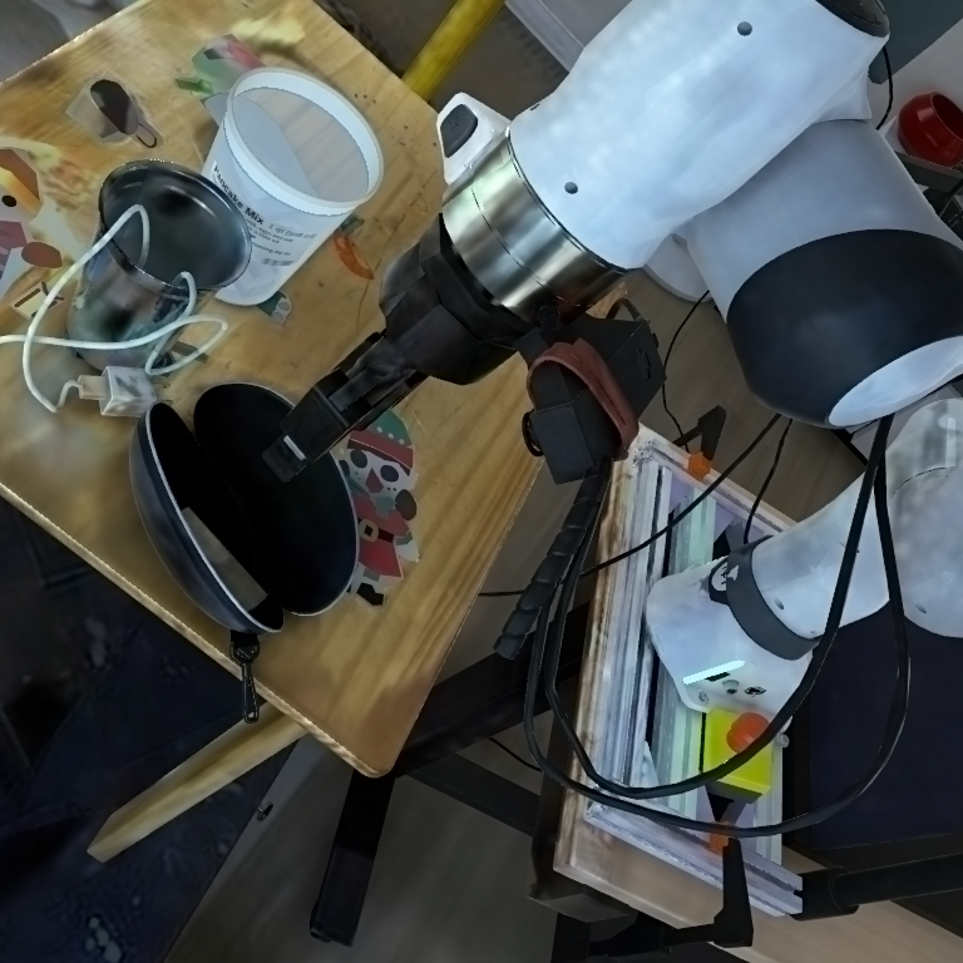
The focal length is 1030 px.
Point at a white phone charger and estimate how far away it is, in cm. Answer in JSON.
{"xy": [117, 390], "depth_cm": 65.0}
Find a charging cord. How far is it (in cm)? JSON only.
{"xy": [172, 326], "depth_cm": 56.8}
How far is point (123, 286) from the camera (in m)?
0.601
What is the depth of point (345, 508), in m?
0.674
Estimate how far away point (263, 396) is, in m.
0.684
